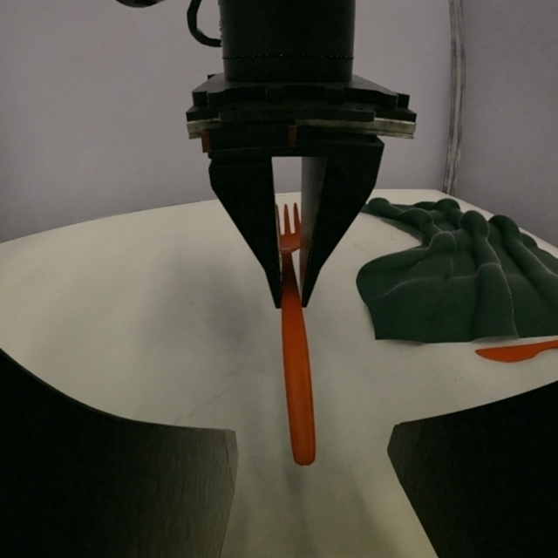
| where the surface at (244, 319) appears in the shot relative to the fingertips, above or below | above |
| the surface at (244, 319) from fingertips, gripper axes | left by 3.7 cm, then down by 2.3 cm, then forward by 14.8 cm |
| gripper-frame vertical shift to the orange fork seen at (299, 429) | down by 1.9 cm |
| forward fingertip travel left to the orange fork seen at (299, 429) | 1.9 cm |
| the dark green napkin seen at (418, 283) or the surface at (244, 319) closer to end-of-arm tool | the surface at (244, 319) |
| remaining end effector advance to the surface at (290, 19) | 2.5 cm |
